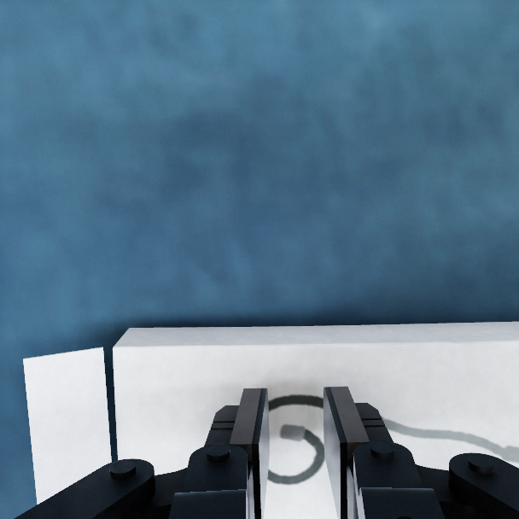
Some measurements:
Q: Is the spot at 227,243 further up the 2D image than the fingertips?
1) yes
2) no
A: 1
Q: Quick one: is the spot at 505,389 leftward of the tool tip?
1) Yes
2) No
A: 2
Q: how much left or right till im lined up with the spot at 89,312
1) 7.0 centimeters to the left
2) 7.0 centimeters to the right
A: 1
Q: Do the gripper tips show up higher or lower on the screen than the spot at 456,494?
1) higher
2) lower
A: 1
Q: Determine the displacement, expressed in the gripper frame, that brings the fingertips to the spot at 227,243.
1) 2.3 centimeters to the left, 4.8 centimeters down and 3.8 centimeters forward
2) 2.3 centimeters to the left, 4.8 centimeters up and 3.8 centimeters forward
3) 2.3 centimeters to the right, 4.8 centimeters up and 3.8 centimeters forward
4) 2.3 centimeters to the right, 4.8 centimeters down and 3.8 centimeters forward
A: 2
